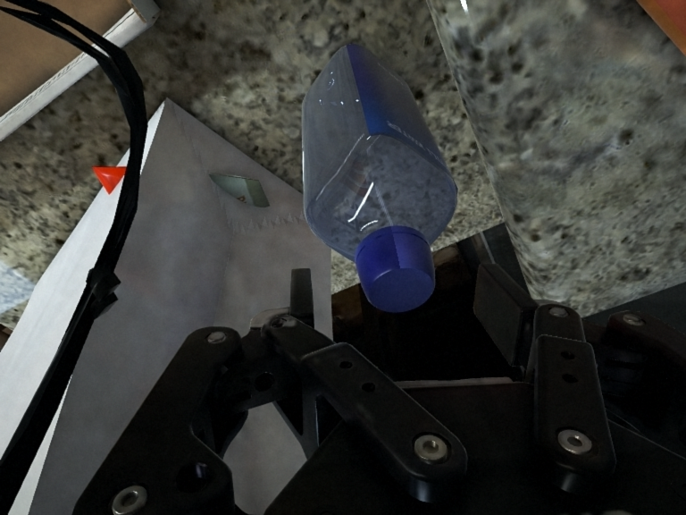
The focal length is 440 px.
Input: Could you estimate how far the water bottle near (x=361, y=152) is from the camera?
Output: 7.1 in
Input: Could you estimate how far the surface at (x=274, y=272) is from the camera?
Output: 11.1 in
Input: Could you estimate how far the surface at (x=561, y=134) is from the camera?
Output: 7.9 in
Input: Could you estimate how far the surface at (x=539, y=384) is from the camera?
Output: 3.6 in
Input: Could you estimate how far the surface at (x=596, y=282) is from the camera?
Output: 10.6 in
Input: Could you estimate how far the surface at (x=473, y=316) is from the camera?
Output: 64.9 in
